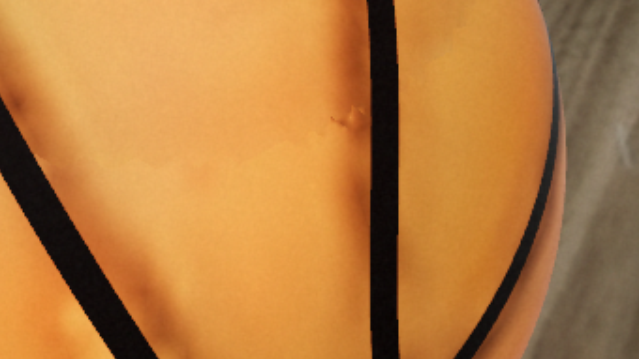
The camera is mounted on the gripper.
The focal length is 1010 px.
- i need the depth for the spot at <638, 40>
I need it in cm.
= 27.1
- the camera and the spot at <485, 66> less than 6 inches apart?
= Yes.
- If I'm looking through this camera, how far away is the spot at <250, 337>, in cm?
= 8.8
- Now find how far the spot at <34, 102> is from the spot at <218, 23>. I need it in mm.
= 17
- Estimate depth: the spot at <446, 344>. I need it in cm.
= 10.2
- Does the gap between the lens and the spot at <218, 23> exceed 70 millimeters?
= Yes.
